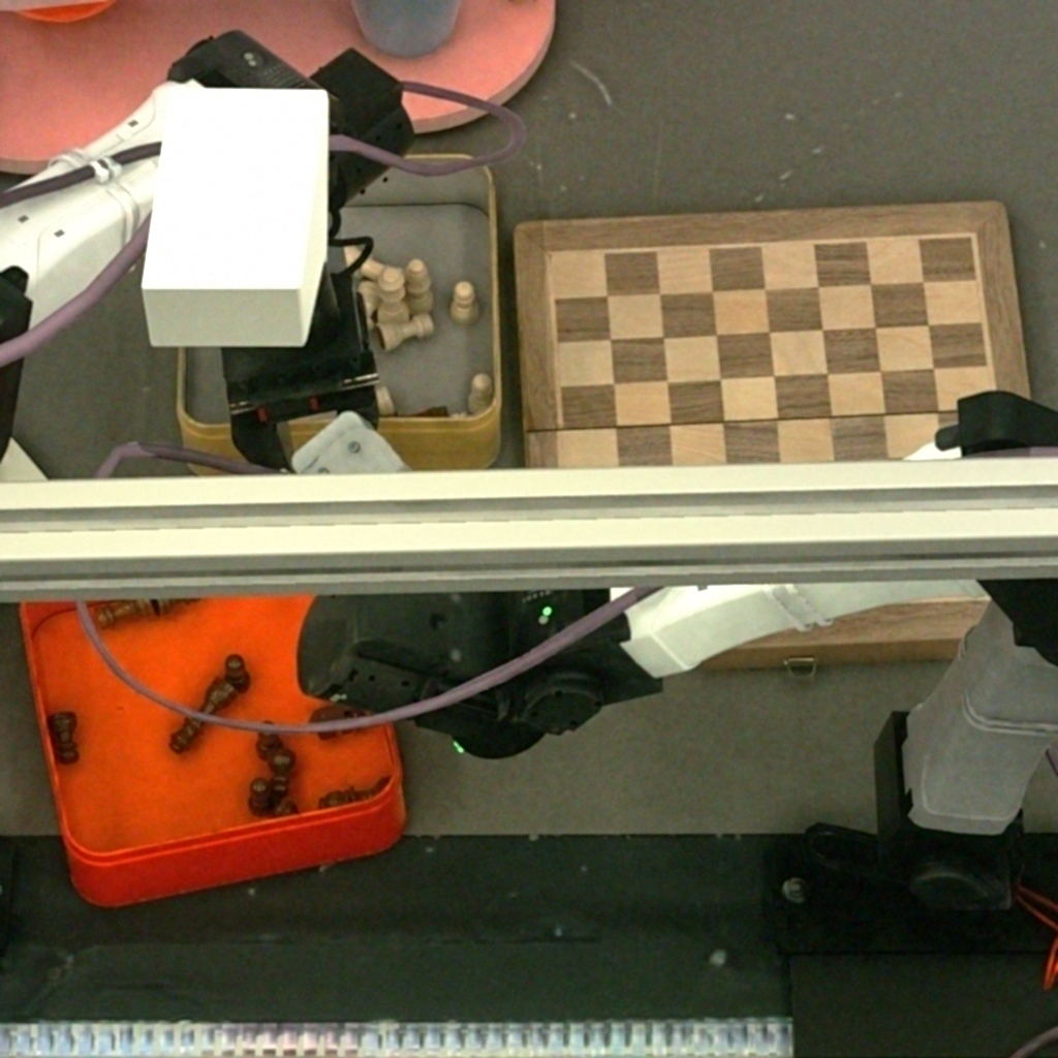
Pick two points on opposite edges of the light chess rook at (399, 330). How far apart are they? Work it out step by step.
Actual span ≈ 3.3 cm
Edges: (378, 338), (431, 320)
Span in the image = √((431 - 378)² + (338 - 320)²) = 56 px
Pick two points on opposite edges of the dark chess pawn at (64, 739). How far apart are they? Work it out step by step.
Actual span ≈ 3.0 cm
Edges: (60, 711), (69, 765)
Span in the image = √((69 - 60)² + (765 - 711)²) = 55 px
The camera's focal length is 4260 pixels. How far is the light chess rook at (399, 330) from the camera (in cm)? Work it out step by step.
Distance = focal length × actual span / span in the image = 4260 × 3.3 / 56 = 251.0 cm
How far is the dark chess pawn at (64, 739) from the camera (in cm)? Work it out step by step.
Distance = focal length × actual span / span in the image = 4260 × 3.0 / 55 = 232.4 cm
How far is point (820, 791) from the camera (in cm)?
235.2
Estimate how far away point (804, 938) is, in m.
2.280
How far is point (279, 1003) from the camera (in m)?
2.286
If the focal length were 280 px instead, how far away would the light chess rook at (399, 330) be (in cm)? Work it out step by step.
Distance = focal length × actual span / span in the image = 280 × 3.3 / 56 = 16.5 cm
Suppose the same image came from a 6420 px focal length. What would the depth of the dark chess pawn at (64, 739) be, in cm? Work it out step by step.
Distance = focal length × actual span / span in the image = 6420 × 3.0 / 55 = 350.2 cm
